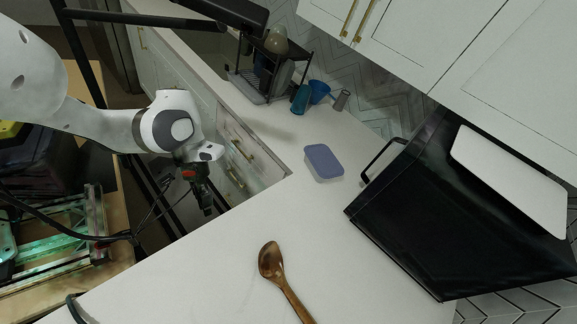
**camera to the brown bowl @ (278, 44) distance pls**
around 88 centimetres

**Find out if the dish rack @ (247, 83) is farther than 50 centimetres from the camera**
yes

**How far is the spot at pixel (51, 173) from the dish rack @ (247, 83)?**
around 81 centimetres

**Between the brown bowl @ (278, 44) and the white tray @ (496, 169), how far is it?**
around 84 centimetres

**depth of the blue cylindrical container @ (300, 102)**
around 100 centimetres

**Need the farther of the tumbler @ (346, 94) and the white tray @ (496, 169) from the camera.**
the tumbler

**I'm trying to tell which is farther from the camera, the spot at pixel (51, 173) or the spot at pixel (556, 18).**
the spot at pixel (51, 173)

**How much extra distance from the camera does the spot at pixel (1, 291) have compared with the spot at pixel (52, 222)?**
around 11 centimetres

